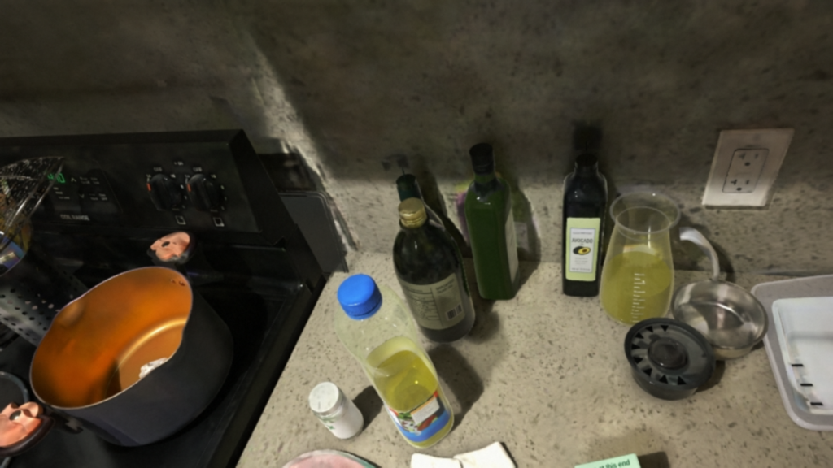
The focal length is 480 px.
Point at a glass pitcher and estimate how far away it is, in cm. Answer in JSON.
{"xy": [642, 240], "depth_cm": 57.6}
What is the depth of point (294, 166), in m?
0.793
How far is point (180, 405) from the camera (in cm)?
63.6
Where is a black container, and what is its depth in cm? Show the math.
Location: (682, 357)
Endpoints: (638, 385), (694, 329)
Apparent size = √((694 − 638)² + (385 − 329)²) = 79 px
Real size ≈ 10.0 cm
Distance from the camera = focal length × real size ÷ apparent size = 480 × 10.0 ÷ 79 = 60.8 cm
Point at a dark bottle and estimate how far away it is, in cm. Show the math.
Location: (585, 194)
Endpoints: (561, 224), (604, 226)
Apparent size = √((604 − 561)² + (226 − 224)²) = 43 px
Real size ≈ 5.4 cm
Distance from the camera = focal length × real size ÷ apparent size = 480 × 5.4 ÷ 43 = 60.3 cm
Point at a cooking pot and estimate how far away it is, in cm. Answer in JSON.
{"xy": [115, 342], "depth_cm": 76.4}
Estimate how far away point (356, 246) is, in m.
0.908
